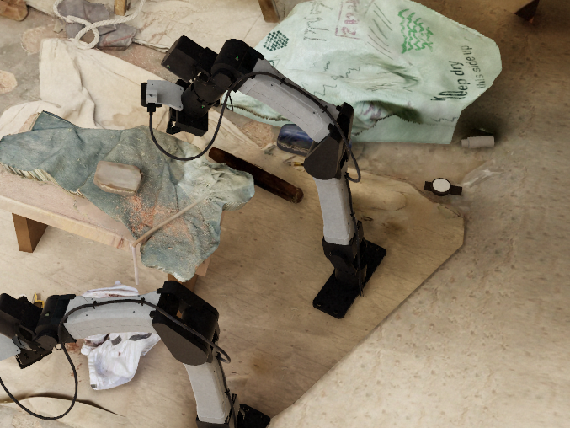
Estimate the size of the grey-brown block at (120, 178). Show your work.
Real span ≈ 8.8 cm
Edges: (95, 174), (141, 182)
Span in the image = sqrt((141 - 95)^2 + (182 - 174)^2) = 47 px
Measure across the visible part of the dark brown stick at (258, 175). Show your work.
Real span ≈ 23.3 cm
Edges: (210, 150), (302, 199)
Span in the image = sqrt((302 - 210)^2 + (199 - 150)^2) = 104 px
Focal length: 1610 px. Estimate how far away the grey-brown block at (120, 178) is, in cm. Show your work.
Distance = focal length * real span / span in the image = 1610 * 8.8 / 47 = 301.4 cm
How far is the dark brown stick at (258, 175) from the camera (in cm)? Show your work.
Distance = focal length * real span / span in the image = 1610 * 23.3 / 104 = 360.7 cm
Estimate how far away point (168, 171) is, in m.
3.071
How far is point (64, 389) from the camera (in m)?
3.100
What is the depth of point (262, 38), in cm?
368.9
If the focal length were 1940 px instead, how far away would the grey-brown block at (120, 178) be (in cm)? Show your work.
Distance = focal length * real span / span in the image = 1940 * 8.8 / 47 = 363.2 cm
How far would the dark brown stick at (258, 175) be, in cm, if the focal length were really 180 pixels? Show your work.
Distance = focal length * real span / span in the image = 180 * 23.3 / 104 = 40.3 cm
